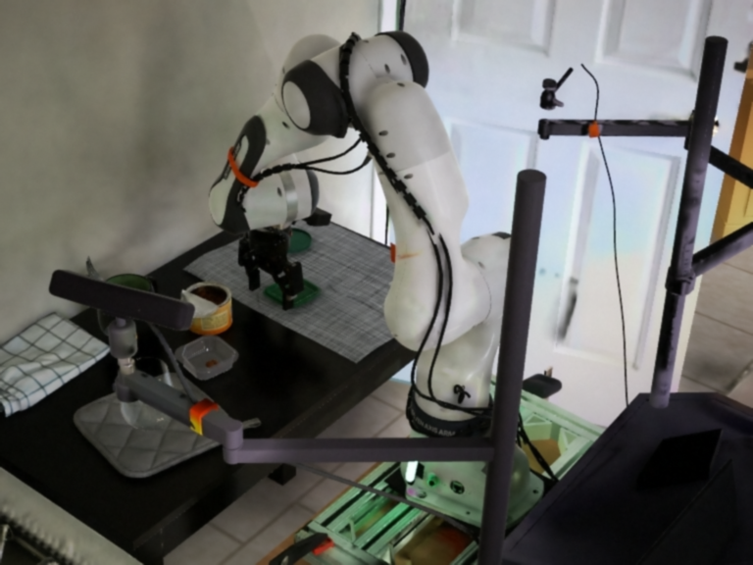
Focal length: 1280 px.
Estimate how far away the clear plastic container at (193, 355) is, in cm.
218.4
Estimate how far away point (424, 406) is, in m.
1.872
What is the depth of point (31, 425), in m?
2.081
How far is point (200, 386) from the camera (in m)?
2.179
